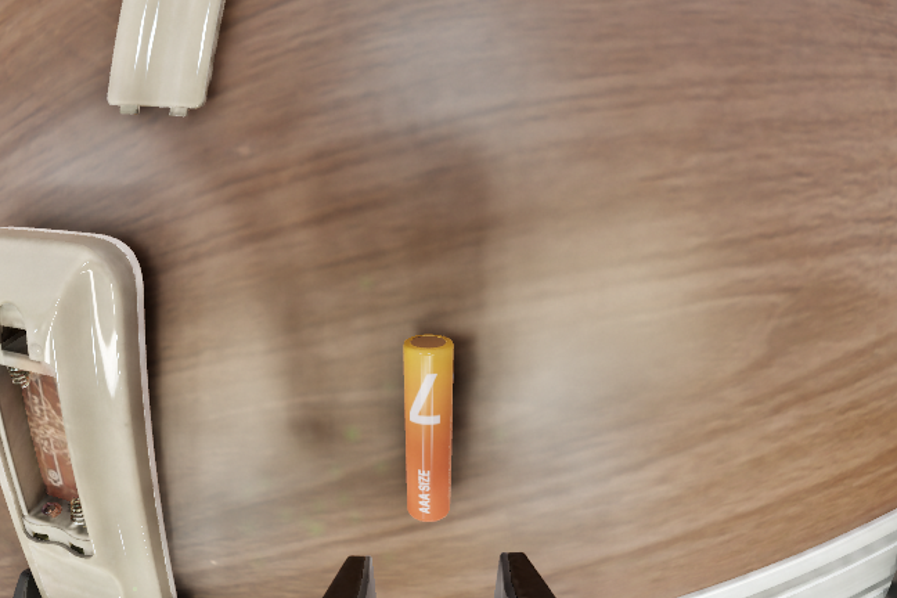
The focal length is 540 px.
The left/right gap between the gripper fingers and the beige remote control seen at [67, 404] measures 3.0 in to the left.
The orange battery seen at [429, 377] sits 1.6 in from the gripper's fingertips.
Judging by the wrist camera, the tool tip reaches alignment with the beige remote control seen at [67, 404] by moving up.
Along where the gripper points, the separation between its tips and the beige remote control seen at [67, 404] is 0.6 in.
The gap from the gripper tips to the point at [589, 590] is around 2.8 in.
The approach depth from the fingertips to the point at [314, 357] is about 1.5 in.
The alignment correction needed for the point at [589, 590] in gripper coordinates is 1.9 in to the right and 1.8 in down.
